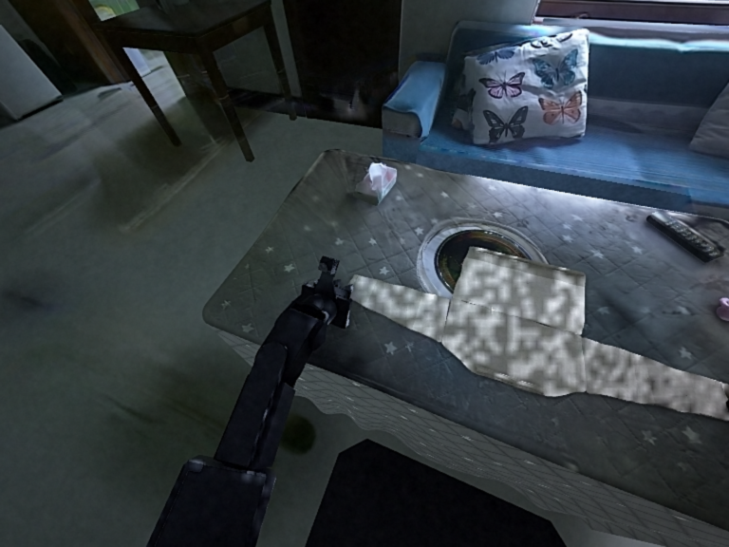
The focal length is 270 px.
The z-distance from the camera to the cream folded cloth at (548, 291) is 0.570 m.
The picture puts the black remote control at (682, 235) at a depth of 0.624 m.
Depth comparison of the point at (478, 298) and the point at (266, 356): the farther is the point at (478, 298).
